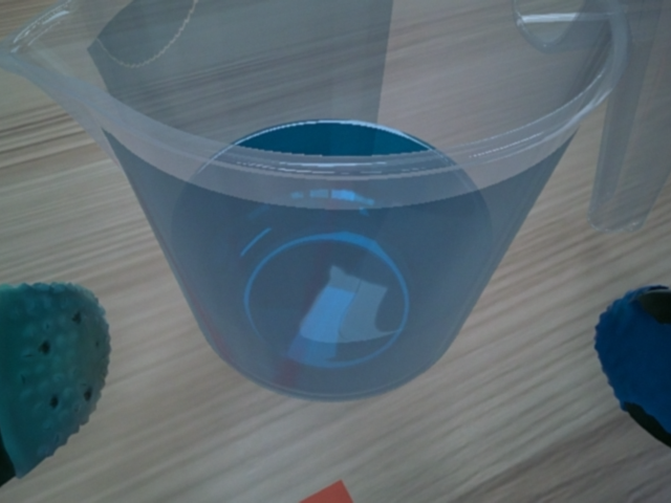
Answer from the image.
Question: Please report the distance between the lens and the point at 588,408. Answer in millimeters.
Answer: 138 millimetres

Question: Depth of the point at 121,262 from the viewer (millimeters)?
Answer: 163 millimetres

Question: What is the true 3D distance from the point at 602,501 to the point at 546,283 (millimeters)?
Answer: 62 millimetres

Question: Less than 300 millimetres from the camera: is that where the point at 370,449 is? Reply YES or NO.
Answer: YES

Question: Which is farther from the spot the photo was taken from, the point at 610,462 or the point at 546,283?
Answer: the point at 546,283

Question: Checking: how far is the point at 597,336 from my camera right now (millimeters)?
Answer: 104 millimetres

